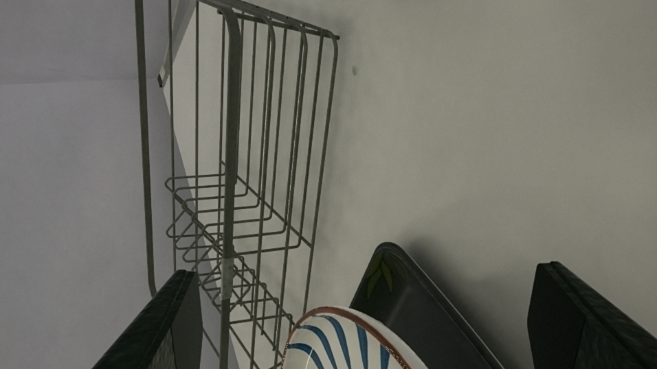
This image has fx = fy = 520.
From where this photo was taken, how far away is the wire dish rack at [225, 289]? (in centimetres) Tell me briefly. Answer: The depth is 44.2 cm.
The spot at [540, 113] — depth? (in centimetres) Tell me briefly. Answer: Maybe 29.6 cm.
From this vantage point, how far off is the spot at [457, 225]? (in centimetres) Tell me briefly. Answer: About 36.0 cm from the camera.
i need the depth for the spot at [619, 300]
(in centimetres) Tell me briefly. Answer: Somewhere near 27.1 cm.
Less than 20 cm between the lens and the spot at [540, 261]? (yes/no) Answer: no
